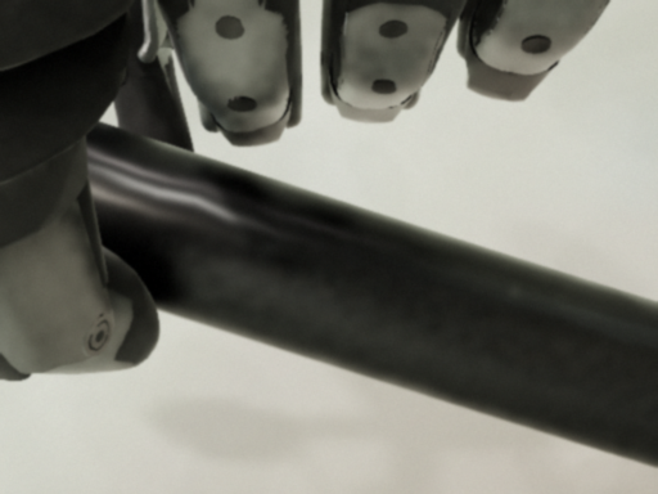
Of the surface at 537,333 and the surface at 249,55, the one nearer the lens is the surface at 249,55.
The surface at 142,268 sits 9 cm from the camera.
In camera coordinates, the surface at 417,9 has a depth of 6 cm.
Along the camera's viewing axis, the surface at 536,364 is 9 cm out.
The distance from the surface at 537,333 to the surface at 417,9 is 4 cm.
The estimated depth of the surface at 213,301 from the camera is 9 cm.
